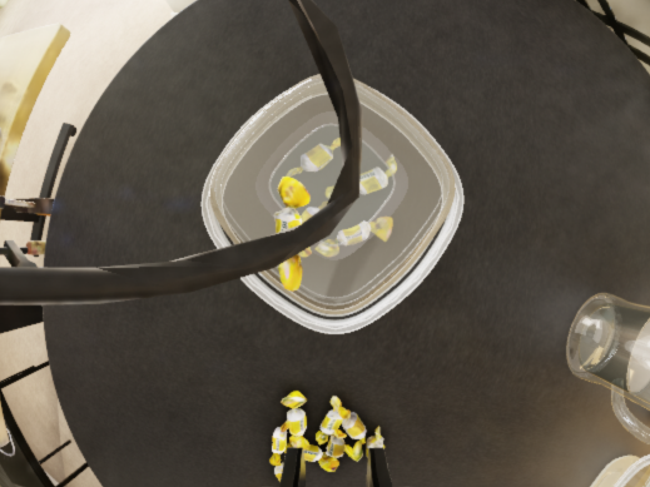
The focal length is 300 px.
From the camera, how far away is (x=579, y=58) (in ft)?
0.73

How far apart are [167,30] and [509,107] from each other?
35.6cm

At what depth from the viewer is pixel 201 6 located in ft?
0.77

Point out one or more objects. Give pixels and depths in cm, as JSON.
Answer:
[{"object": "yellow wrapped candy", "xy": [293, 200], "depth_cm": 15.9}, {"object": "clear glass mug", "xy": [628, 336], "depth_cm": 14.7}]

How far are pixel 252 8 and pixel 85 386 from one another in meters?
0.44

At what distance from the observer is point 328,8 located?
232 millimetres

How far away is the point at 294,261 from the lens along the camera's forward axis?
6.55 inches

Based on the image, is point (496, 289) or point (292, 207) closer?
point (292, 207)

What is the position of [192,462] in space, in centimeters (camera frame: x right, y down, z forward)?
(-14.1, 22.3, 23.2)

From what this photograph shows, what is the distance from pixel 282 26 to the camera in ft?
0.76

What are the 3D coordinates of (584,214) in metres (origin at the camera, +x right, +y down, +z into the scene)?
(0.259, -0.032, 0.223)

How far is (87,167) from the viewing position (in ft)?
0.78

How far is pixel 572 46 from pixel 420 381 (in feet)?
1.40

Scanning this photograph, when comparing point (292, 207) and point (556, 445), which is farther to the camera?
point (556, 445)

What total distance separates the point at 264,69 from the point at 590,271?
0.37m

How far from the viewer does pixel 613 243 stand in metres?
0.22

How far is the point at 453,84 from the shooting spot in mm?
228
